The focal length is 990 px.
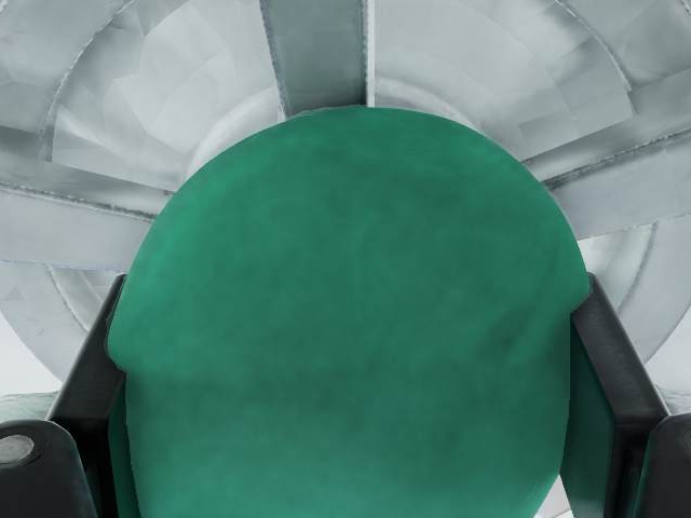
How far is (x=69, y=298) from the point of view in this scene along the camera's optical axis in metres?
0.180

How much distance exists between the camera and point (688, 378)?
0.678 feet

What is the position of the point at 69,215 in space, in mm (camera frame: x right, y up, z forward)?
(-42, 7, 150)

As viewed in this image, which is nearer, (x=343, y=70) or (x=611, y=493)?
(x=611, y=493)

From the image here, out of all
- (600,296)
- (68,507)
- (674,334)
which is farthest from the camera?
(674,334)

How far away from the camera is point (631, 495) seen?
10.3cm

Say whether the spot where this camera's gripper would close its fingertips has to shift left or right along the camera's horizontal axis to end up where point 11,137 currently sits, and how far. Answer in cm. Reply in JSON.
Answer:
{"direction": "left", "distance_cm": 5.3}

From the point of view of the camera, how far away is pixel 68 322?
0.596 feet

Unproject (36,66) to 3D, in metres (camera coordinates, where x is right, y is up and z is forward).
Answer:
(-0.047, 0.029, 0.150)

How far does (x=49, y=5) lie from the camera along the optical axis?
0.144 meters

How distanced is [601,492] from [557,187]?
0.053 metres

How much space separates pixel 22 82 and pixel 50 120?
0.41 inches

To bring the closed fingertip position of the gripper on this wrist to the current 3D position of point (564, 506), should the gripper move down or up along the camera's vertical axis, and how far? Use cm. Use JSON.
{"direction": "down", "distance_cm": 3.9}

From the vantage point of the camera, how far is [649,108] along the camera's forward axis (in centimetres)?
14.8

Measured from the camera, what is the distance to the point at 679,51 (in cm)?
14.9

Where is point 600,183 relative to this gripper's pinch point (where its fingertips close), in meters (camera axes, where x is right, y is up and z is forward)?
(0.037, 0.020, 0.002)

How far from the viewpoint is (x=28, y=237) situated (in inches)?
5.99

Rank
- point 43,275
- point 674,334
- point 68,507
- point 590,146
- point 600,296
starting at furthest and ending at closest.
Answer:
point 674,334 > point 43,275 > point 590,146 > point 600,296 > point 68,507

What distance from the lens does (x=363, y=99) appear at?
139 millimetres

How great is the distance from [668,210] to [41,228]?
96 millimetres

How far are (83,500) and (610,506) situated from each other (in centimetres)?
5.7

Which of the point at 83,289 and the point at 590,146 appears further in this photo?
the point at 83,289

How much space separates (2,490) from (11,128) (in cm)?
8.1

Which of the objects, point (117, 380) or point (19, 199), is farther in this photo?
point (19, 199)

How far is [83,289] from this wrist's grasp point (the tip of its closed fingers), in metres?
0.065

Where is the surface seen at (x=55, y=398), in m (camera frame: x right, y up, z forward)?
(-0.032, -0.015, 0.109)
